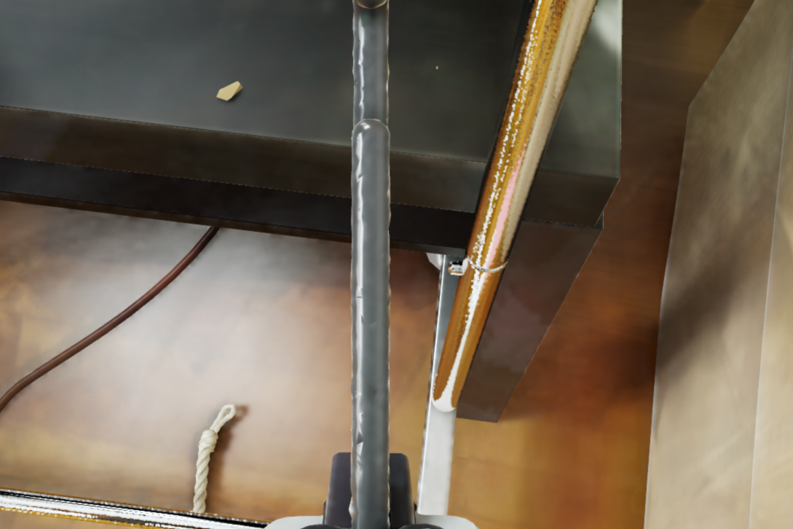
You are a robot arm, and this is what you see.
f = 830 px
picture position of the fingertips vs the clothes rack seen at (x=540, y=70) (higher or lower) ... Lower.
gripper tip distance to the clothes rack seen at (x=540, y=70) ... 170 millimetres.
